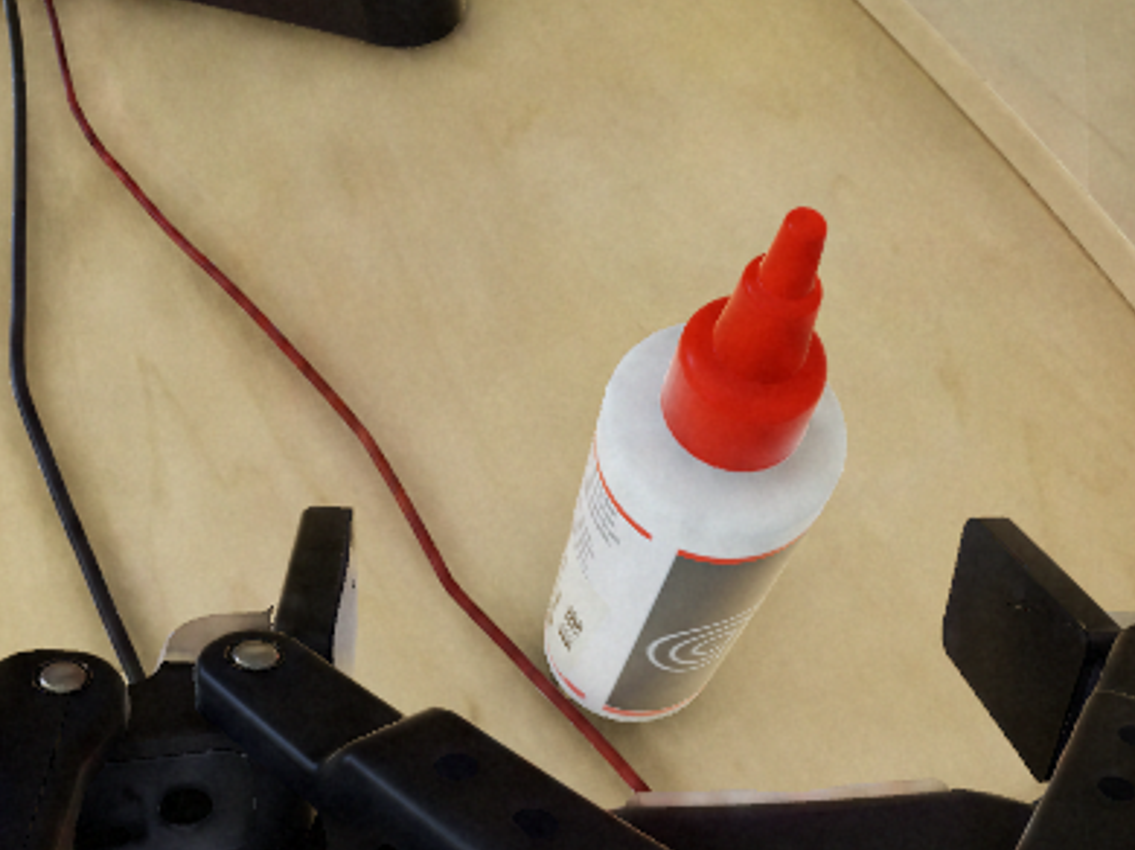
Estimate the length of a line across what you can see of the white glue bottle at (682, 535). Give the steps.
True size: about 3.8 cm
Endpoints: (579, 493), (779, 575)
Size in the image = sqrt((779 - 579)^2 + (575 - 493)^2) = 216 px
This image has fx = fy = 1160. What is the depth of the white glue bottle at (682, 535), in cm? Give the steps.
Distance = focal length * true size / size in the image = 1160 * 3.8 / 216 = 20.4 cm
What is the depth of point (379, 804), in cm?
8.5
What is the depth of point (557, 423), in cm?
30.1
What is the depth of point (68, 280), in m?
0.325
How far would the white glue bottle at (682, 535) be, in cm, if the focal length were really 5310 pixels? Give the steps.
Distance = focal length * true size / size in the image = 5310 * 3.8 / 216 = 93.4 cm
